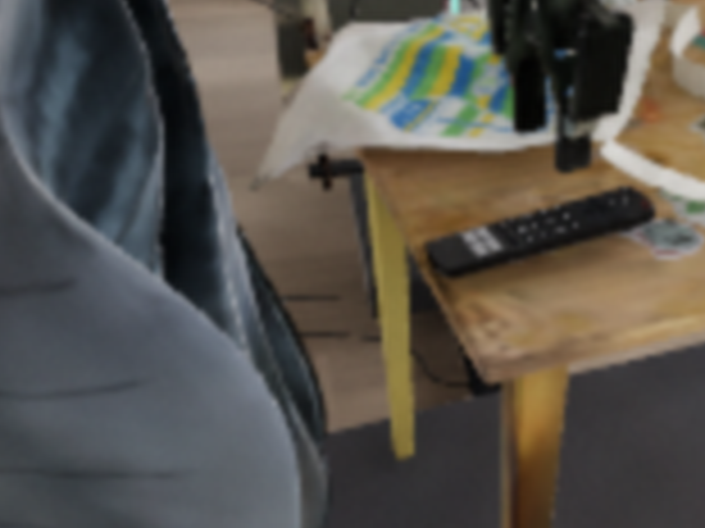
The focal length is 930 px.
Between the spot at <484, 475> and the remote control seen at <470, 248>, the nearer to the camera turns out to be the remote control seen at <470, 248>.
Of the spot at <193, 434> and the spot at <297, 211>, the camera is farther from the spot at <297, 211>.
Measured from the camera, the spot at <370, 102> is 78 cm away.
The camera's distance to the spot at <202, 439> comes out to 44 cm.
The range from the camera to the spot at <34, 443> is 44 cm.
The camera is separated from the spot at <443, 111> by 78 cm.
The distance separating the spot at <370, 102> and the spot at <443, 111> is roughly 6 cm.
